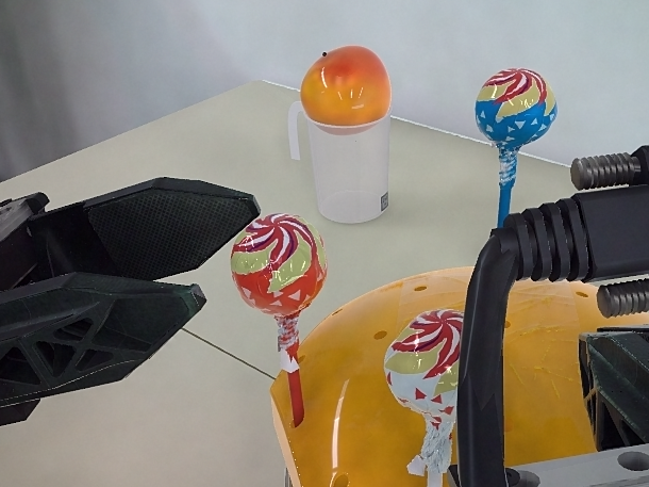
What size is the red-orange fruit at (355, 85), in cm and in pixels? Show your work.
Physical span ≈ 7.5 cm
Edges: (301, 85), (390, 85)
Apparent span = 390 − 301 = 89 px
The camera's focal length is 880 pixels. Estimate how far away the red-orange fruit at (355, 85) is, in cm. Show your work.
Depth = focal length × physical span / apparent span = 880 × 7.5 / 89 = 74.2 cm
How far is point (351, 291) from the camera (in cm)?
69.0
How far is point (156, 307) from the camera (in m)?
0.211
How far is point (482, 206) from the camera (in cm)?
80.5
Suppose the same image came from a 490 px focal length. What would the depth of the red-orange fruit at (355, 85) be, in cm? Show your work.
Depth = focal length × physical span / apparent span = 490 × 7.5 / 89 = 41.3 cm
